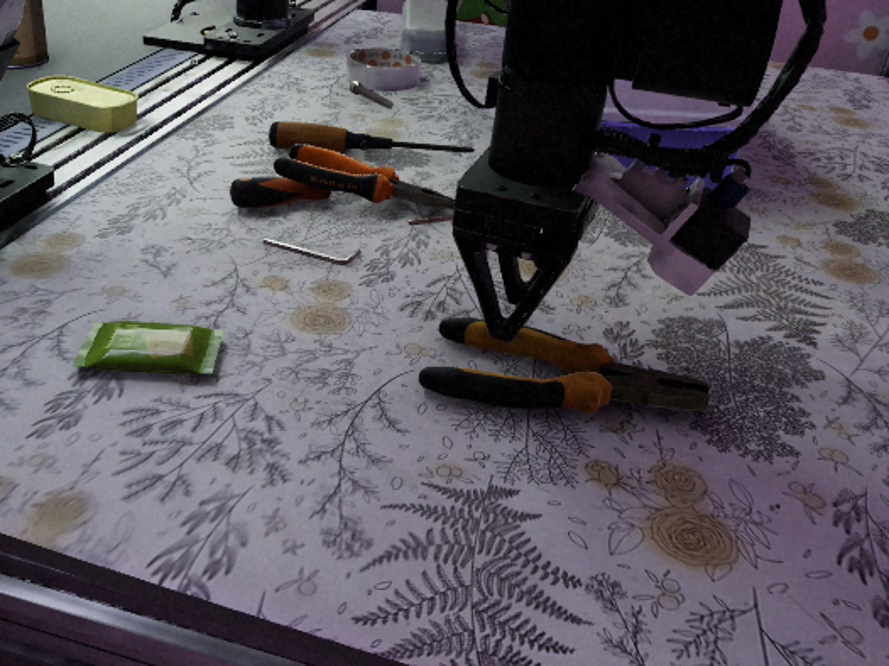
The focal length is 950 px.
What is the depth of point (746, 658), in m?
0.40
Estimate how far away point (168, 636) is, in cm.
40.6
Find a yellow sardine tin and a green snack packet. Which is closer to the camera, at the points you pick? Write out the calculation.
Yellow sardine tin: pixel (54, 97), depth ≈ 87.7 cm
Green snack packet: pixel (191, 352), depth ≈ 55.6 cm
Comparison: 55.6 < 87.7
Answer: green snack packet
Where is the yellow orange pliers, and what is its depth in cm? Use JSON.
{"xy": [594, 382], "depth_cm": 53.2}
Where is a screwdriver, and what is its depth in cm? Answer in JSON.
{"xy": [343, 142], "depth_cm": 86.1}
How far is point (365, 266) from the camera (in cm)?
68.4
